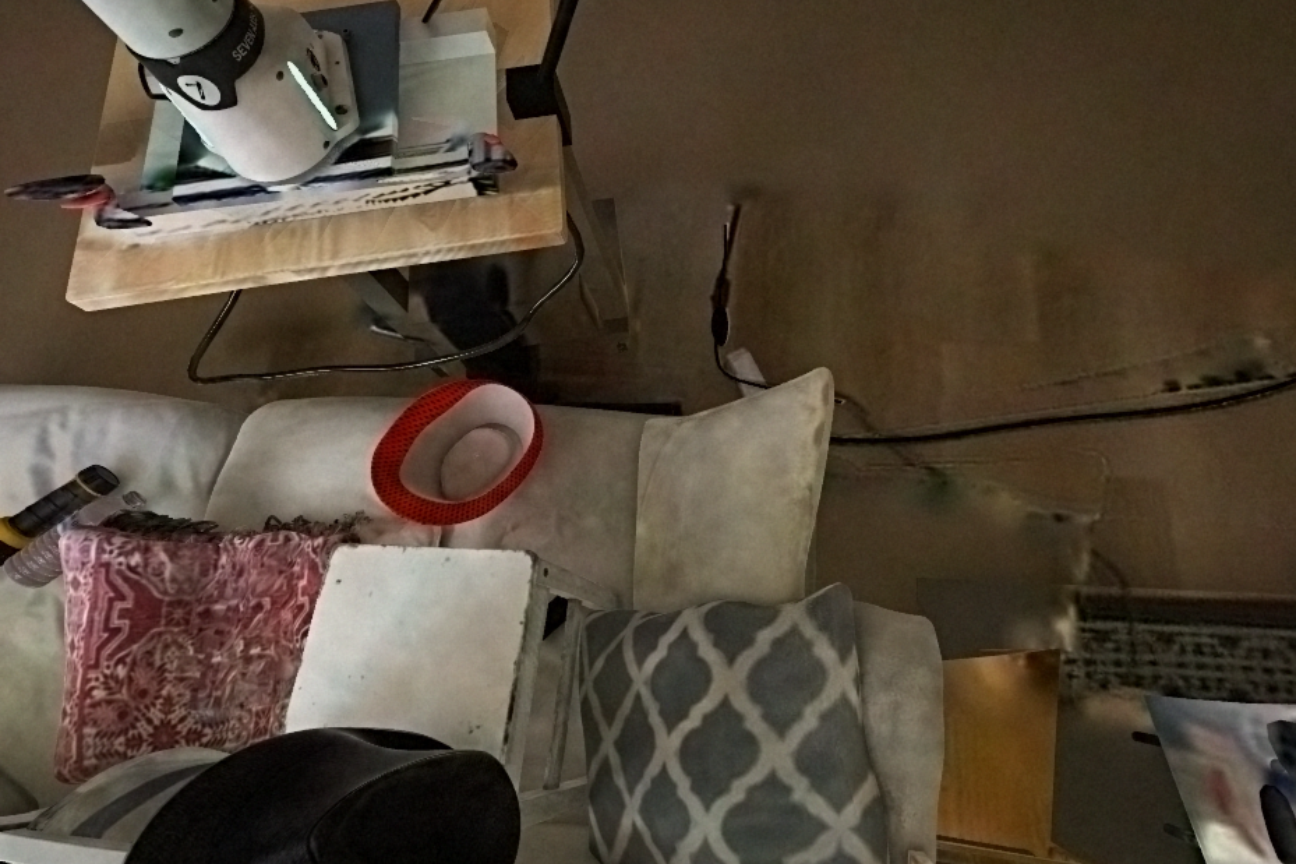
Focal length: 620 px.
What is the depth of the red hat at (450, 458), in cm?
91.4
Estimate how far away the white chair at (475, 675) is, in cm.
71.2
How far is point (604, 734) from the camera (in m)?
0.774
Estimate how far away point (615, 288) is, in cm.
139.2
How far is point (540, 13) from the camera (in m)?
0.841
